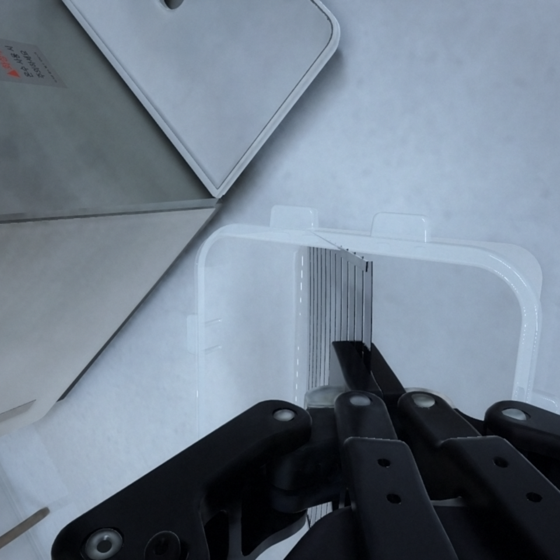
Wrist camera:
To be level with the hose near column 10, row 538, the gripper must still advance 20 centimeters.
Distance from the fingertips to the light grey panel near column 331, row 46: 13 centimeters.
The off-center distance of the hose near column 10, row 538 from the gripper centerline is 22 centimeters left.
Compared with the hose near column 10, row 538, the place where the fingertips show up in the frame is higher.
